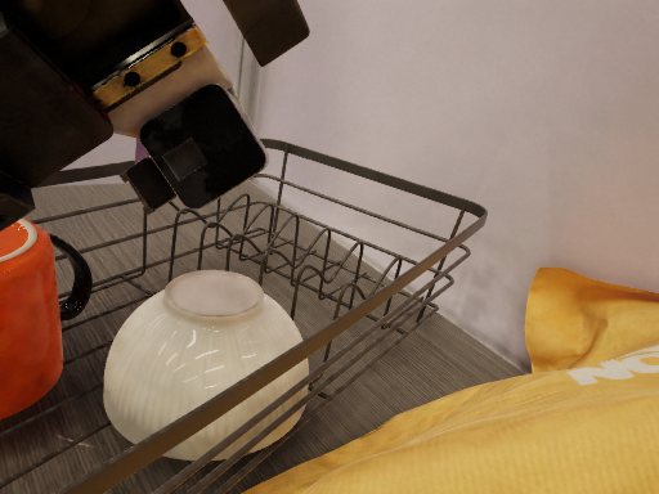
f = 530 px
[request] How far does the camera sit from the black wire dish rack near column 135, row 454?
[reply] 15.9 cm
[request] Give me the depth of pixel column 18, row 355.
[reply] 26.8 cm
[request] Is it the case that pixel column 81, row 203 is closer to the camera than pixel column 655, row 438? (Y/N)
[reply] N
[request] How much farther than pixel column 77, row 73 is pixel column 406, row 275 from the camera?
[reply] 10.8 cm
